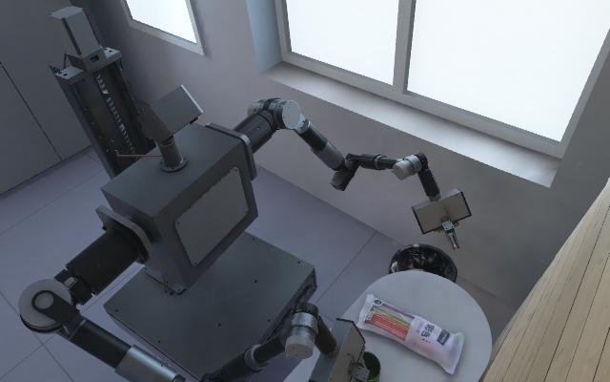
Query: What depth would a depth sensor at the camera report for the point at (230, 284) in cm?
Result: 145
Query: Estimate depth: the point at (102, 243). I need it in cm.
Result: 91
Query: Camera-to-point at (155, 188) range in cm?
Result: 96
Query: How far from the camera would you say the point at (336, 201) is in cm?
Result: 214
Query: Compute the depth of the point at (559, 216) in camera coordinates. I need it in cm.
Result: 134
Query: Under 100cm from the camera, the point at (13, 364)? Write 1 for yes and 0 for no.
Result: 0
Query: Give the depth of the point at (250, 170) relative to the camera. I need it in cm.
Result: 117
